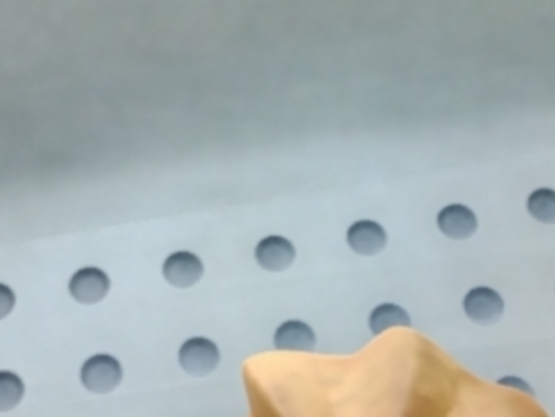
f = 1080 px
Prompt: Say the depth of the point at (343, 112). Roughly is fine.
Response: It's about 20 cm away.

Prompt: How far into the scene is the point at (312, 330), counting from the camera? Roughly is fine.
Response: 18 cm.

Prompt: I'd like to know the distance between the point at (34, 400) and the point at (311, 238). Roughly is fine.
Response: Estimated: 5 cm.

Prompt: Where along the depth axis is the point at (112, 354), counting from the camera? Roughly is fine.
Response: 17 cm from the camera.

